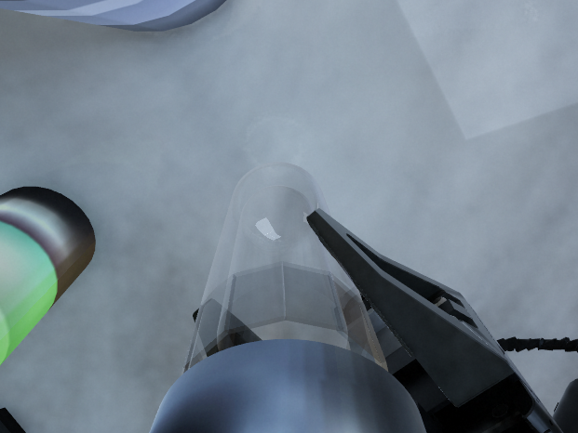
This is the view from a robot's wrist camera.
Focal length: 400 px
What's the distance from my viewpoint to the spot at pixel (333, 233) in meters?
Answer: Close to 0.144 m.
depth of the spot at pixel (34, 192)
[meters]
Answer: About 0.234 m.
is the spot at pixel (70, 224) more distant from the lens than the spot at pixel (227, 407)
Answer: yes
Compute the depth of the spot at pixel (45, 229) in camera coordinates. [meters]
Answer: 0.213 m, roughly.
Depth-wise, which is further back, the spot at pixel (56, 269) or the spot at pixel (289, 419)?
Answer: The spot at pixel (56, 269) is farther.
